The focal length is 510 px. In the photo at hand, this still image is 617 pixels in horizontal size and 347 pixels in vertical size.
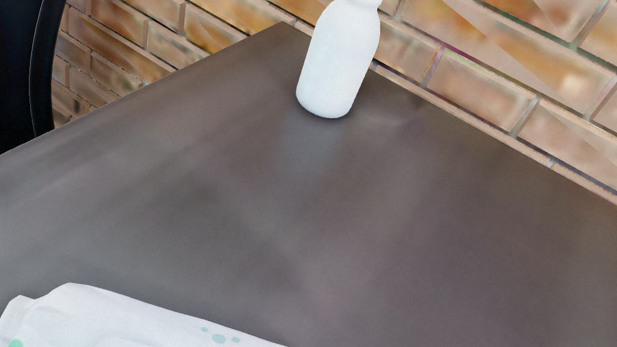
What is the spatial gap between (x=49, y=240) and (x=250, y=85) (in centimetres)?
26.9

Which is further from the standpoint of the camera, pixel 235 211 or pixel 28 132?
pixel 28 132

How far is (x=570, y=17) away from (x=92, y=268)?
1.655 feet

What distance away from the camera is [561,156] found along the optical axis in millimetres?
594

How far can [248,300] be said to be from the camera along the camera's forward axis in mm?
348

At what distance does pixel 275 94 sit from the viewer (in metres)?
0.542

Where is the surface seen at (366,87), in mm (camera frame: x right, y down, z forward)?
(69, -102, 609)

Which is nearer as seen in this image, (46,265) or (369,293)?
(46,265)

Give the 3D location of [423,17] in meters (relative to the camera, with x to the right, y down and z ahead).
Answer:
(0.134, -0.182, 0.598)

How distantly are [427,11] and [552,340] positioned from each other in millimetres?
376

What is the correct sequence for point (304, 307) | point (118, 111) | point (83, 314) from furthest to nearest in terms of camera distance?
point (118, 111) > point (304, 307) > point (83, 314)

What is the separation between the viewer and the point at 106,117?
440 millimetres

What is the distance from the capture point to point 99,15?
2.835 ft

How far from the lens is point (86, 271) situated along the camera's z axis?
328 millimetres

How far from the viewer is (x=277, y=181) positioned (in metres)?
0.443

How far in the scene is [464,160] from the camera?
21.81 inches

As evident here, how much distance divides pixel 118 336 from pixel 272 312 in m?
0.117
